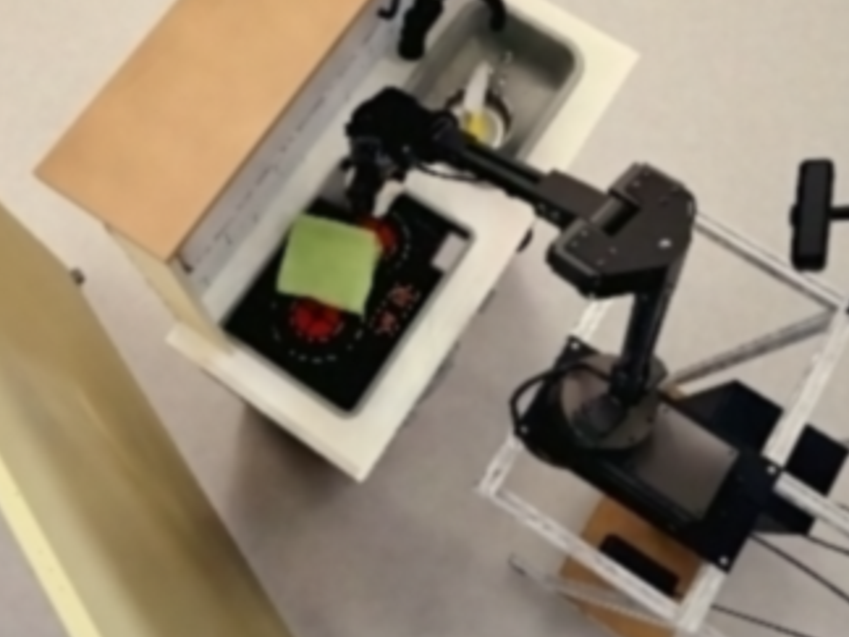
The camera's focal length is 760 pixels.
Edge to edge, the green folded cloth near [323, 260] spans 106 millimeters.
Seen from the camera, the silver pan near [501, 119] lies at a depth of 1035 millimeters.
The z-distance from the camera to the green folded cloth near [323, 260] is 908 millimeters.
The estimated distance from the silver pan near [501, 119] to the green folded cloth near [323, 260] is 339 millimeters.
